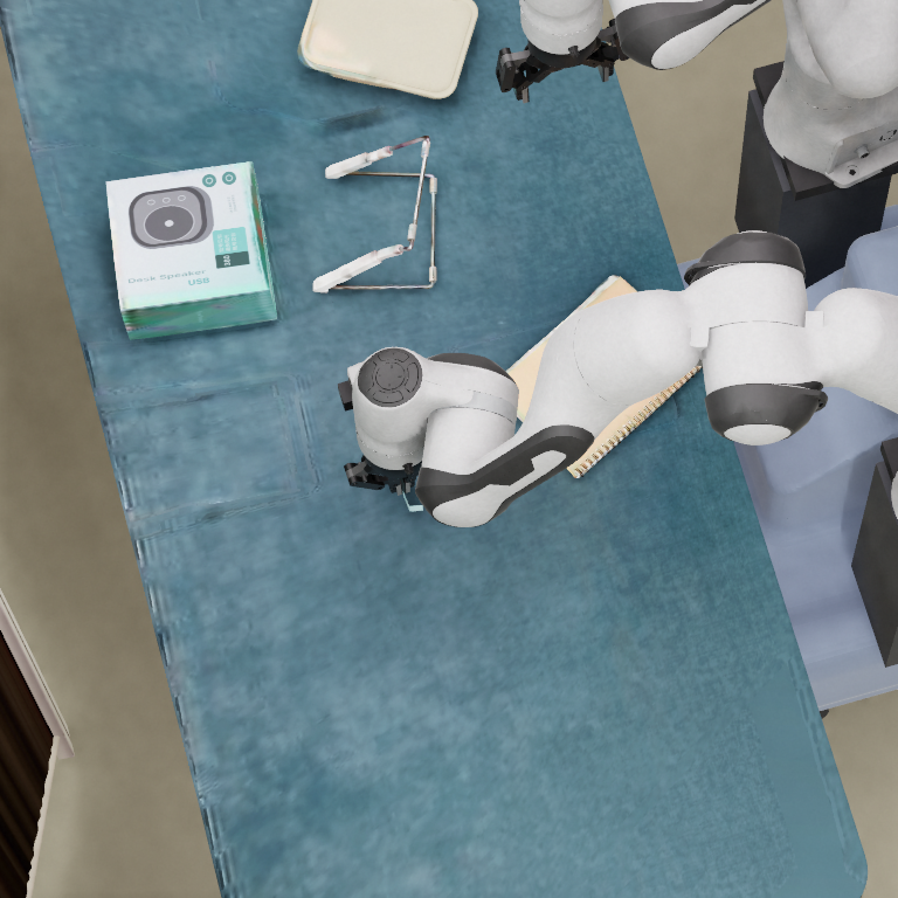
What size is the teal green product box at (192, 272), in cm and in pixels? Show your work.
True size ≈ 18.9 cm
Edge pixels: (178, 172), (201, 330)
Apparent size = √((201 - 178)² + (330 - 172)²) = 160 px
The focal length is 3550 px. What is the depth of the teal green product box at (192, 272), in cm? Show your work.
Depth = focal length × true size / apparent size = 3550 × 18.9 / 160 = 419.3 cm
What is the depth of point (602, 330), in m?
3.591
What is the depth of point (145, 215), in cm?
416.8
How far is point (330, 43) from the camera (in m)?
4.297
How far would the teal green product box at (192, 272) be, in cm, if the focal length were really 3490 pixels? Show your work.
Depth = focal length × true size / apparent size = 3490 × 18.9 / 160 = 412.3 cm
